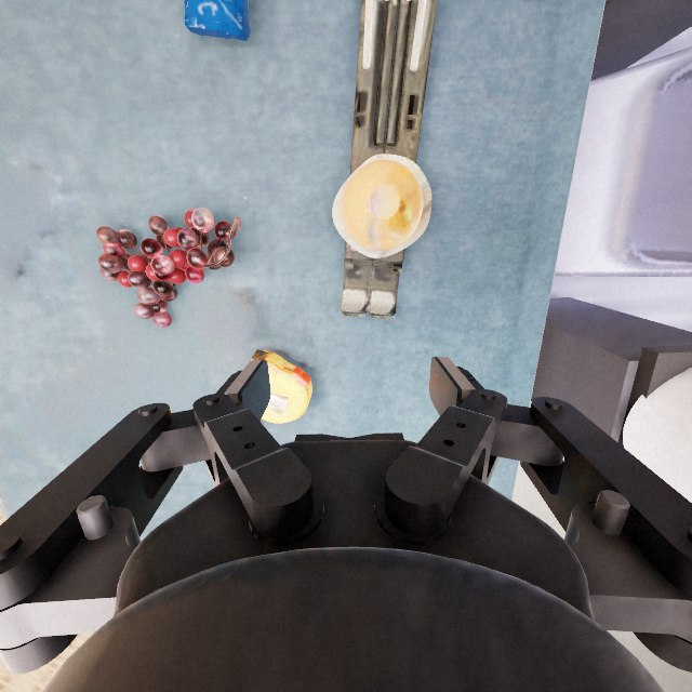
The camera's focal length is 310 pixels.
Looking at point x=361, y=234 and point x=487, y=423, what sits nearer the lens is point x=487, y=423.
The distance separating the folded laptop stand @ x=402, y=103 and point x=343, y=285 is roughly 16 centimeters.
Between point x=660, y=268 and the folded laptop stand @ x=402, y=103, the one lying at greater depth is point x=660, y=268.
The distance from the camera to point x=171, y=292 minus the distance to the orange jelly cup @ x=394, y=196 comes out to 8 centimeters.
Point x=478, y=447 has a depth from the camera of 7 centimeters.
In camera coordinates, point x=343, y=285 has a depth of 31 centimeters.
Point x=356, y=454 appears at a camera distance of 8 centimeters.
